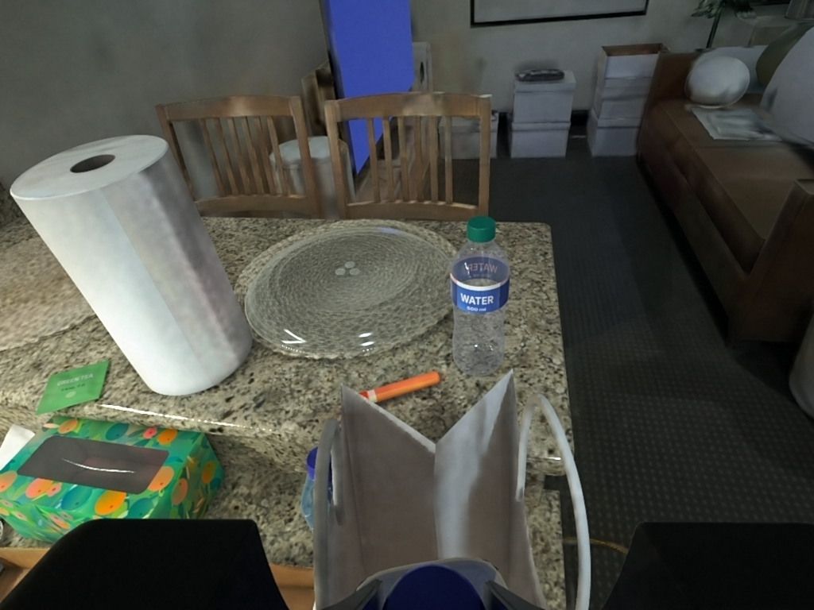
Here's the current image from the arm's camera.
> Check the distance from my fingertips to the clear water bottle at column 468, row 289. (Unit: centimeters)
About 37 cm straight-line.
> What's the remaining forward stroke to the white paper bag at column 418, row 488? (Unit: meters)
It's 0.15 m.
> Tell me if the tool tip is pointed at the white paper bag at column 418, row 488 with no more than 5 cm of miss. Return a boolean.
false
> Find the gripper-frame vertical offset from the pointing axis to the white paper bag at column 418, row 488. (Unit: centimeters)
The gripper should go 9 cm down.
